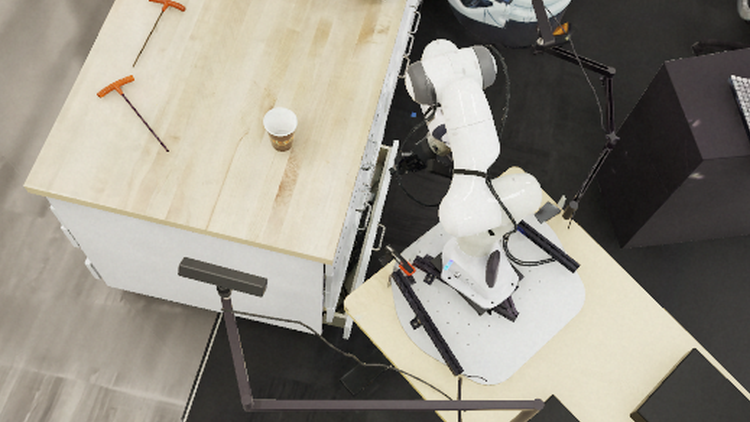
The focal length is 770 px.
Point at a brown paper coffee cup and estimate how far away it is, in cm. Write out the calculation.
Pixel: (283, 120)
Edges: (275, 108), (290, 147)
Apparent span = sqrt((290 - 275)^2 + (147 - 108)^2) = 42 px
Physical span ≈ 11.1 cm
Depth = focal length * physical span / apparent span = 770 * 11.1 / 42 = 203.5 cm
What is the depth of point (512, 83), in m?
3.463
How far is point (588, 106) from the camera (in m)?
3.483
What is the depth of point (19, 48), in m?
3.123
